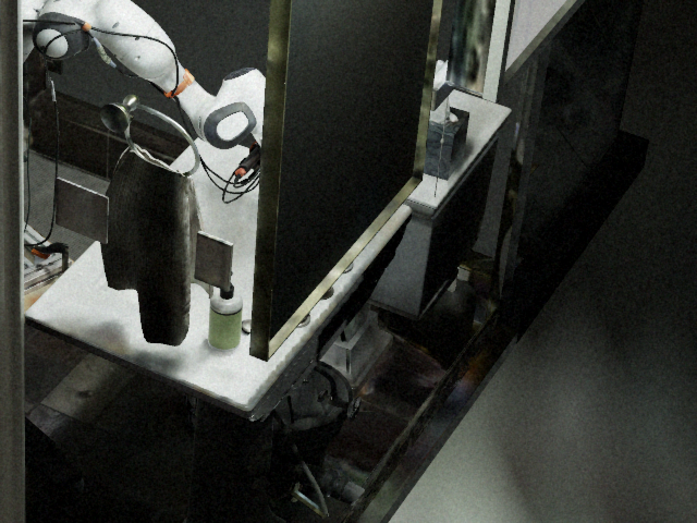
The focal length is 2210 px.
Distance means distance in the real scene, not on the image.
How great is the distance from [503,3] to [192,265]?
868 millimetres

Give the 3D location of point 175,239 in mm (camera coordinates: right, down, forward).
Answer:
(-335, -43, 4297)

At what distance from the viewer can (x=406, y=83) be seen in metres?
4.61

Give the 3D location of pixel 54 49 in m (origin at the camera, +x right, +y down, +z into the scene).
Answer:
(-0.601, -0.433, 4.524)

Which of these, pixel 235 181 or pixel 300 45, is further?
pixel 235 181

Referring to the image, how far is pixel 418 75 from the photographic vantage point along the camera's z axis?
4.67m

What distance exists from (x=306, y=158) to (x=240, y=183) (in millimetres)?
564

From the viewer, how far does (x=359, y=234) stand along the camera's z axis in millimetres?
4682

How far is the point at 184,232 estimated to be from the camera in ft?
14.05

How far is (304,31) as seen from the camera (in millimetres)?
3991

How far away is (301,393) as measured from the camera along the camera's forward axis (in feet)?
17.98

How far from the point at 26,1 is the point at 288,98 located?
824 mm

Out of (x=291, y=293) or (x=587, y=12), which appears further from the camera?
(x=587, y=12)

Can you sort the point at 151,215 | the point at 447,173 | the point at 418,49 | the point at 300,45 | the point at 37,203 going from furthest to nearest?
the point at 37,203
the point at 447,173
the point at 418,49
the point at 151,215
the point at 300,45

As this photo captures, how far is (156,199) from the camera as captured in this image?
428.8cm

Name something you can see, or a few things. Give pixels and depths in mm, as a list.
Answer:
- soap bottle [223,340]: 4521 mm
- hand towel [150,264]: 4372 mm

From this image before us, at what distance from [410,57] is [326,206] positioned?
1.265ft

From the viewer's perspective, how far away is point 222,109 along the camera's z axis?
15.184ft
